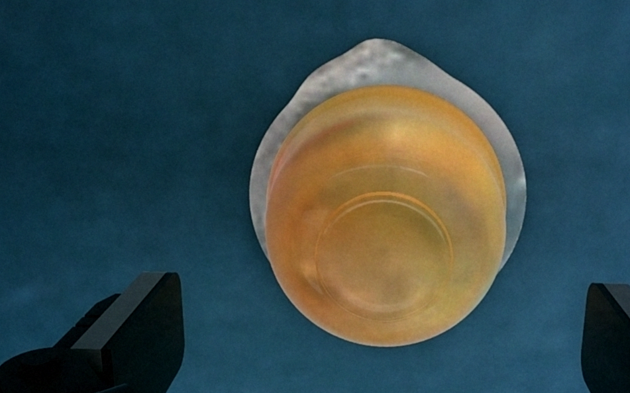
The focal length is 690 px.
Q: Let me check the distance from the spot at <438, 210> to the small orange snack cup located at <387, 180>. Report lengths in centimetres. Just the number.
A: 1.5
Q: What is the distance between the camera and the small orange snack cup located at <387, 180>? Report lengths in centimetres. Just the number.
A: 17.4
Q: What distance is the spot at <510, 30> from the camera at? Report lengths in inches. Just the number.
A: 8.3
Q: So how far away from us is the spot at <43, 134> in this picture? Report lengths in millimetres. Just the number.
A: 236
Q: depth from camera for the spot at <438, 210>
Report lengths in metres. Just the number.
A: 0.174
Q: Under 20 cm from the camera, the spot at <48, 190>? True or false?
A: False
